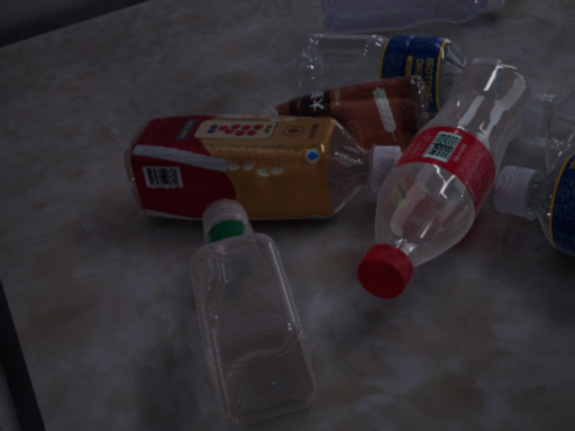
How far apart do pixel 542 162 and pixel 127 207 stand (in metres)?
0.312

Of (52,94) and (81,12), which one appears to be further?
(81,12)

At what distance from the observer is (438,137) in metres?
0.561

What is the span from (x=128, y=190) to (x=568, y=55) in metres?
0.395

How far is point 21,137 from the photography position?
2.649 feet

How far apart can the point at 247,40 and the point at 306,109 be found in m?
0.288

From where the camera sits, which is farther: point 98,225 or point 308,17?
point 308,17

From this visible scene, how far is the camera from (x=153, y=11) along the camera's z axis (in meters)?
1.029

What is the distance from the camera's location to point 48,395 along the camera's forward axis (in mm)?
513

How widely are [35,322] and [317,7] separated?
0.521m

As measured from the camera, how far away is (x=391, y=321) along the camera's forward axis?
51.6 cm

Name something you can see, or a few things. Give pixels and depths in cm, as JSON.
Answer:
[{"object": "plastic soda bottle", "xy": [429, 172], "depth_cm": 53.1}, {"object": "plastic drink bottle", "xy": [256, 150], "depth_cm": 59.0}, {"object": "clear plastic bottle", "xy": [242, 280], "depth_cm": 48.1}]

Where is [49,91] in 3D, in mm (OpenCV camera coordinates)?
(-241, -126, 885)

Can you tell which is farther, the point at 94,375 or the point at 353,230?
the point at 353,230

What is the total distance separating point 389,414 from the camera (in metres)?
0.457

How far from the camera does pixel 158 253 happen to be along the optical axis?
0.615 metres

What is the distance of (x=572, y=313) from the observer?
0.496 m

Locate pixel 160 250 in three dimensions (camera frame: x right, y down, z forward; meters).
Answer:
(-0.090, 0.025, 0.617)
